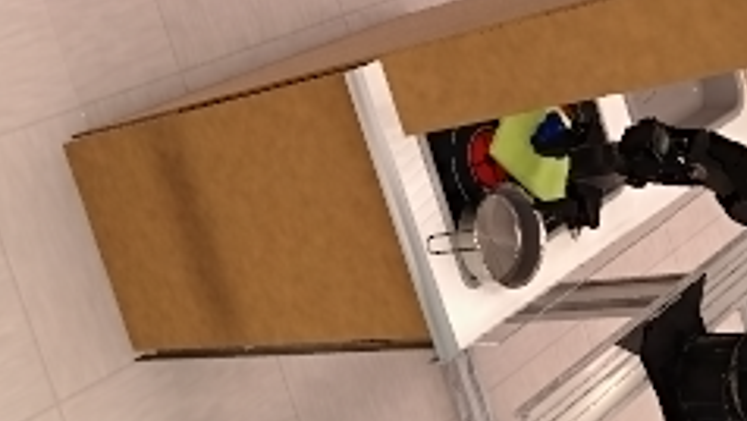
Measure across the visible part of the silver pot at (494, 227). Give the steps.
True size ≈ 9.7 cm
Edges: (496, 285), (508, 182)
Size in pixels = √((508 − 496)² + (285 − 182)²) = 104 px
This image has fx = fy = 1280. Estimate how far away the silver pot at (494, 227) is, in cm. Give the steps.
Depth = focal length × true size / size in pixels = 1280 × 9.7 / 104 = 119.4 cm
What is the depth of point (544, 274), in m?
1.262
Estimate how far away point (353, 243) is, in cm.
121.7
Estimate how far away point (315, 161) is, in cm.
122.1
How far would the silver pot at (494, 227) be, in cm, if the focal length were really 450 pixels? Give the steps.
Depth = focal length × true size / size in pixels = 450 × 9.7 / 104 = 42.0 cm
